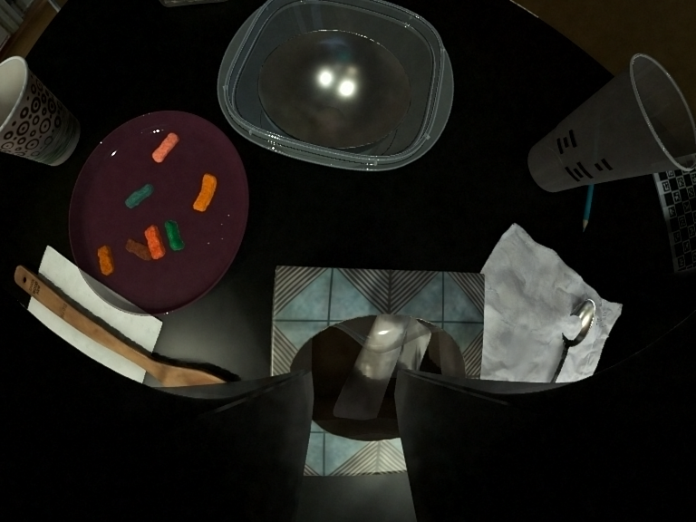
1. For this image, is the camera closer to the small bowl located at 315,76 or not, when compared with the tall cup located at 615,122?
no
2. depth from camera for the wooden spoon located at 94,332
25.3 cm
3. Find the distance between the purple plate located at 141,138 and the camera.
27.7 cm
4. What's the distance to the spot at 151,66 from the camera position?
28.3 cm
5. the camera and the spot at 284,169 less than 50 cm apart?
yes
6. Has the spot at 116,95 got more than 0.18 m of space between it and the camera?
yes
